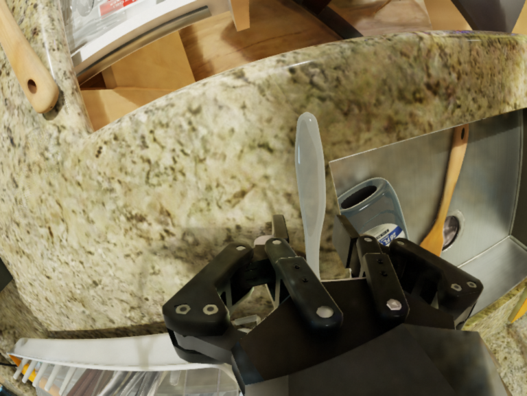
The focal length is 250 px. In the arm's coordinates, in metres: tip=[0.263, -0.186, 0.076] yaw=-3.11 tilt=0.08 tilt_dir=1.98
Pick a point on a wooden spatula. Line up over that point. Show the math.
Wooden spatula: pixel (455, 160)
Going straight down, the gripper lands at: (301, 211)
Gap right in the image ≈ 0.311 m
Gap up in the image ≈ 0.015 m
Image right, in the arm's axes = (cos(yaw), sin(yaw)) = (cos(-3.11), sin(-3.11)) = (-1.000, -0.032)
Image up, in the arm's axes = (-sin(yaw), cos(yaw)) = (0.032, -1.000)
Move = gap right × image right + gap up × image up = 0.311 × (-1.000, -0.032) + 0.015 × (0.032, -1.000) = (-0.311, -0.025) m
Target = tip + move = (0.263, -0.186) + (-0.311, -0.025) = (-0.048, -0.211) m
Distance to move = √((-0.311)² + (-0.025)²) = 0.312 m
Lined up before moving (within 0.02 m)? 0.312 ≥ 0.02, so no
